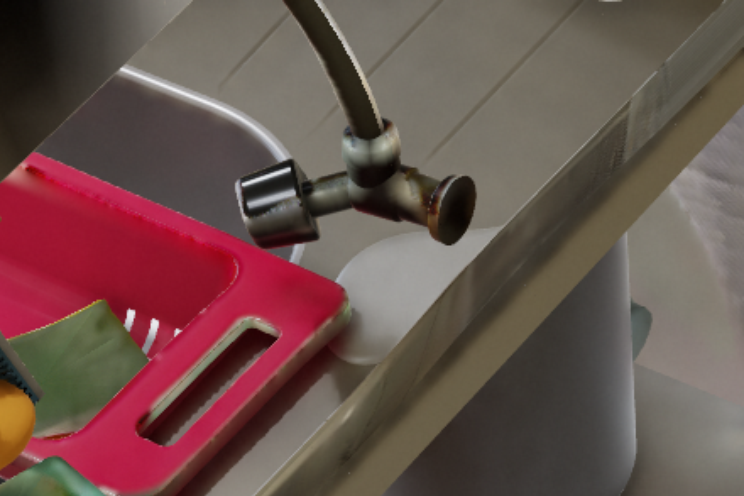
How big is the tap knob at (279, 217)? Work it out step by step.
Real size ≈ 4.3 cm
Edge pixels: (265, 167), (288, 245)
Apparent size = √((288 - 265)² + (245 - 167)²) = 81 px
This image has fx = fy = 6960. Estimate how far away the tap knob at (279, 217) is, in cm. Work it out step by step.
Depth = focal length × real size / apparent size = 6960 × 4.3 / 81 = 369.5 cm
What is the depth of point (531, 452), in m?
4.936
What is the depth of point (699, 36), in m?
3.827
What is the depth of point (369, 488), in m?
3.705
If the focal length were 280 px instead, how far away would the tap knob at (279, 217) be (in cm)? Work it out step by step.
Depth = focal length × real size / apparent size = 280 × 4.3 / 81 = 14.9 cm
